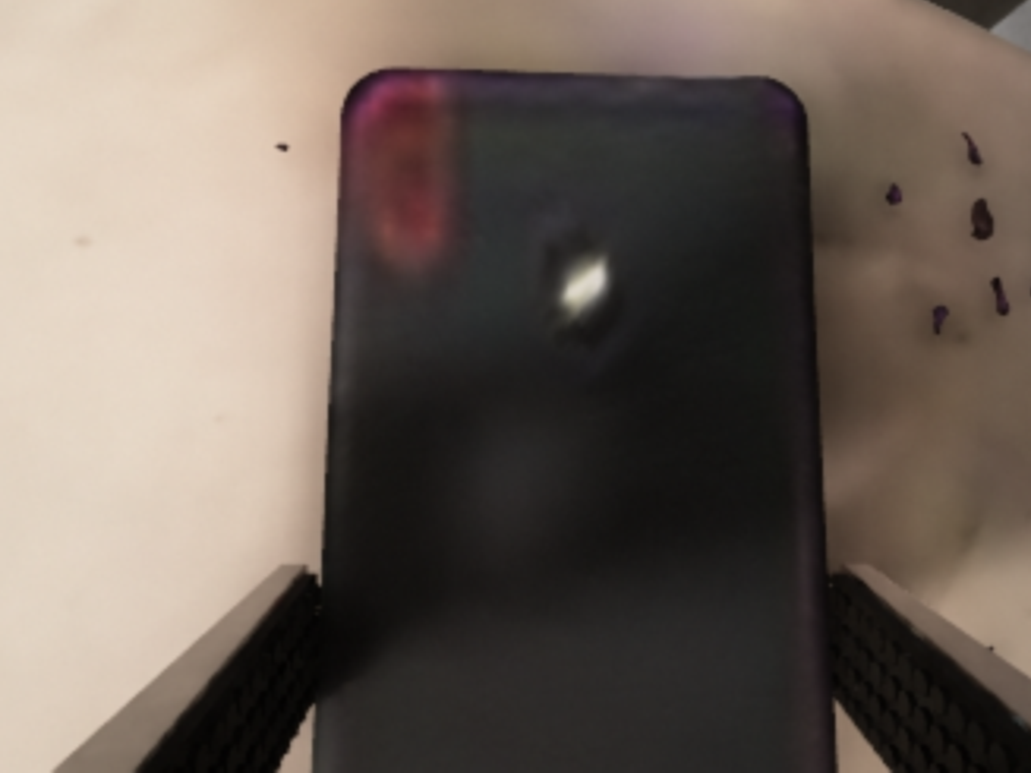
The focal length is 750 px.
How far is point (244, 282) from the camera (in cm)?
14.9
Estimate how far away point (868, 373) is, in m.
0.148
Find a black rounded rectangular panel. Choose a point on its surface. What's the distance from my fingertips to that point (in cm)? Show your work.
Where the fingertips would meet: pixel (570, 603), depth ~ 13.5 cm
Black rounded rectangular panel: pixel (559, 402), depth ~ 12.4 cm
Forward = object depth - fingertip depth = 12.4 - 13.5 = -1.1 cm
Right of the fingertips ~ -0.2 cm
Down from the fingertips ~ -3.7 cm
Distance = sqrt(forward**2 + right**2 + down**2) = sqrt((-1.1)**2 + (-0.2)**2 + (-3.7)**2) = 3.9 cm
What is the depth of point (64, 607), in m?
0.141
